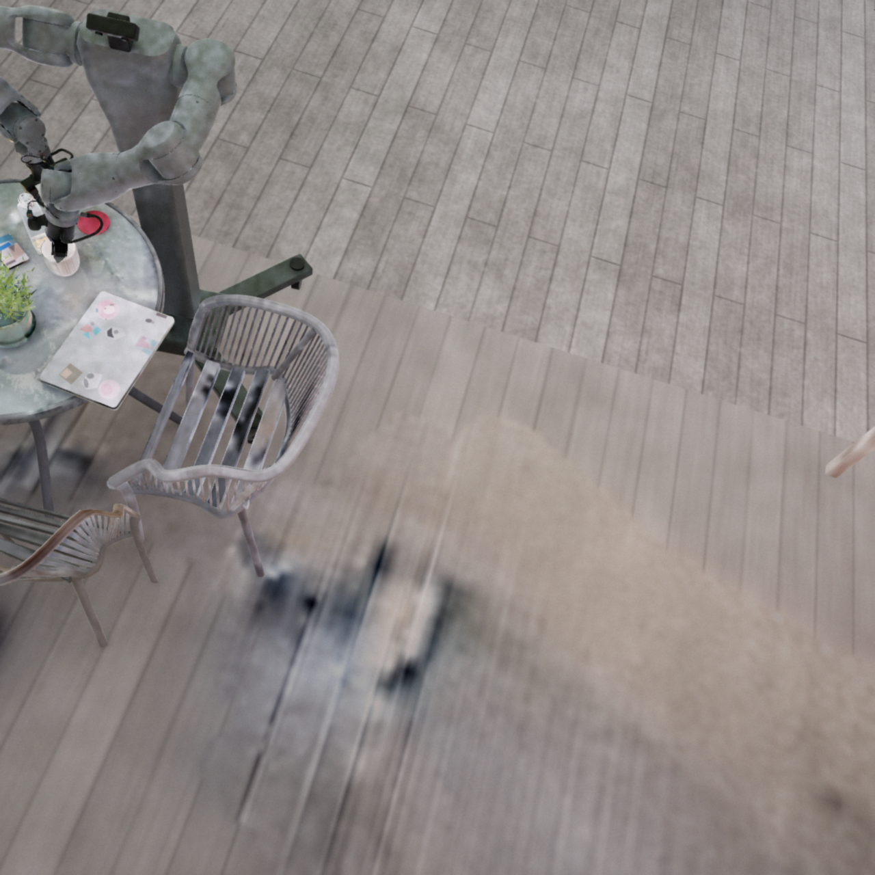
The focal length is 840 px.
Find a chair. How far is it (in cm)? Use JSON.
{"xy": [196, 477], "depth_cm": 211.3}
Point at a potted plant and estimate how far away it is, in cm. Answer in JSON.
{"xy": [20, 314], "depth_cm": 213.1}
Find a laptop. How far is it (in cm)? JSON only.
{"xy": [117, 328], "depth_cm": 222.3}
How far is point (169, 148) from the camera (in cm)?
184.0
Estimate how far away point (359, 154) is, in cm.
369.7
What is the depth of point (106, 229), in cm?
238.9
